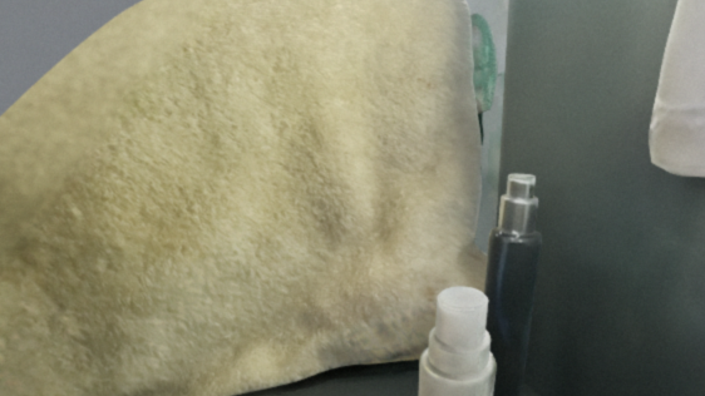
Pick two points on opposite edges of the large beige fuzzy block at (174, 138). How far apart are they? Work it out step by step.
Real size ≈ 25.3 cm
Edge pixels: (142, 0), (236, 394)
Size in the image = √((236 − 142)² + (394 − 0)²) = 405 px
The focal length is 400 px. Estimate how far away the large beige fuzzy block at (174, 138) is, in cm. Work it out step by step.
Distance from the camera = focal length × real size / size in the image = 400 × 25.3 / 405 = 25.0 cm
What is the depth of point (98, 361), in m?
0.255
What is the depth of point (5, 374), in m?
0.229
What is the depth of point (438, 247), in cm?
28.3
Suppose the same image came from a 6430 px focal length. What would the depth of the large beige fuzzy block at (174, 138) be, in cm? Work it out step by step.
Distance from the camera = focal length × real size / size in the image = 6430 × 25.3 / 405 = 401.7 cm
